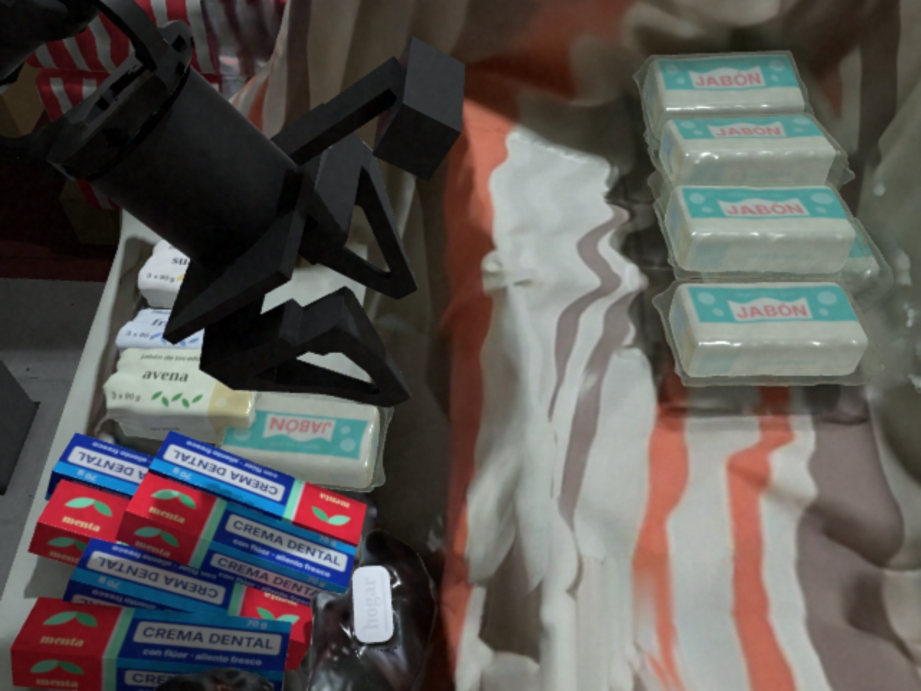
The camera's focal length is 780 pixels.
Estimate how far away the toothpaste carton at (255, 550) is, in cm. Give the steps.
Physical size: about 14.1 cm
Edges: (128, 505), (348, 584)
Size in the image = sqrt((348 - 128)^2 + (584 - 505)^2) = 234 px
Depth = focal length * physical size / size in the image = 780 * 14.1 / 234 = 47.0 cm
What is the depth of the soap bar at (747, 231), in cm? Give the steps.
Physical size: about 11.5 cm
Edges: (660, 231), (860, 231)
Size in the image = 860 - 660 = 200 px
Depth = focal length * physical size / size in the image = 780 * 11.5 / 200 = 44.9 cm
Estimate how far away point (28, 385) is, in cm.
95.0
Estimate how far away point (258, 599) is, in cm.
48.2
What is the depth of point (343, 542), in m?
0.514
